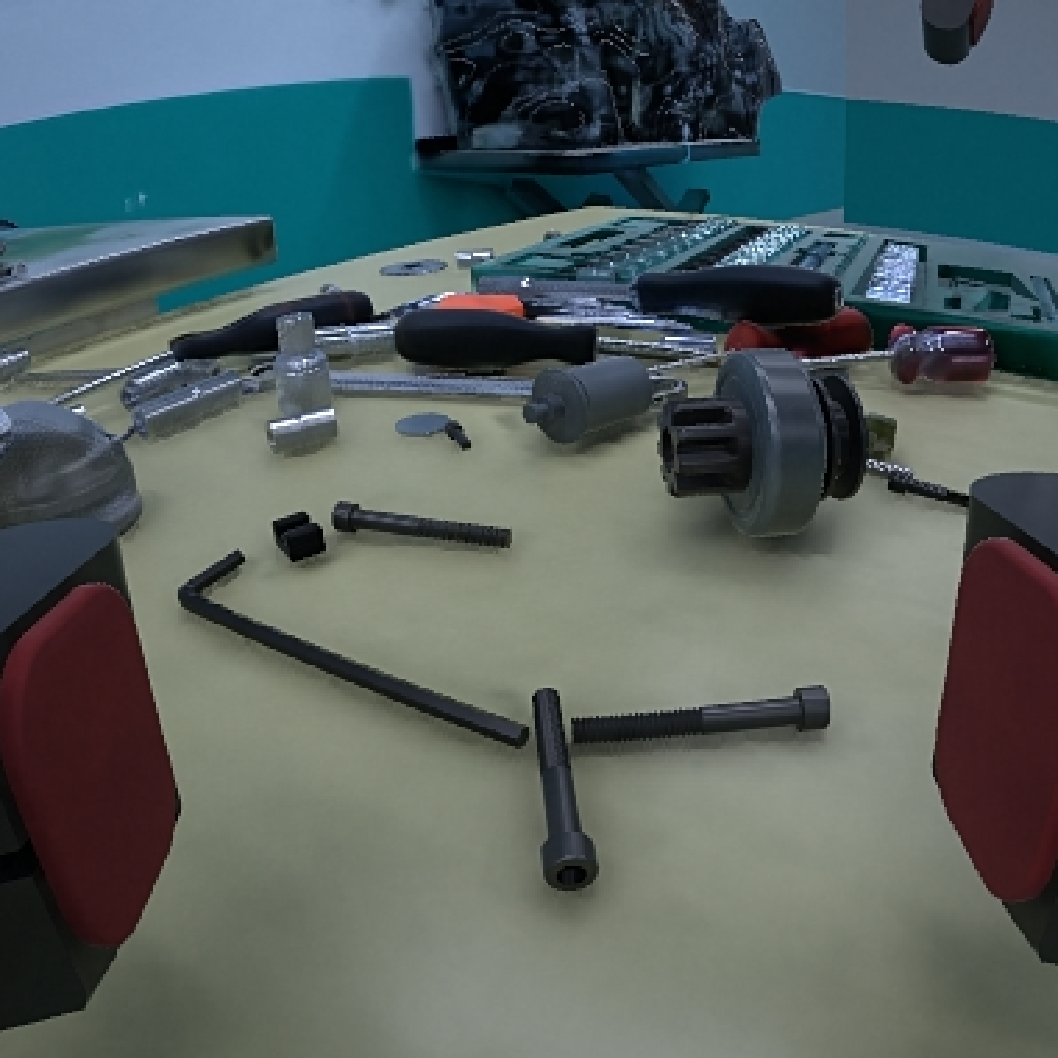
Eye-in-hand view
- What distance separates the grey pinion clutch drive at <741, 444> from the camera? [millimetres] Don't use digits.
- Two hundred two millimetres.
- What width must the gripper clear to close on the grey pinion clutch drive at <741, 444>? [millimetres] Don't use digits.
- Fifty-three millimetres.
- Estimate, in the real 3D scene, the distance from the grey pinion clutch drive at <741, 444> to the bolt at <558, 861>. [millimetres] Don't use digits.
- One hundred eighteen millimetres.
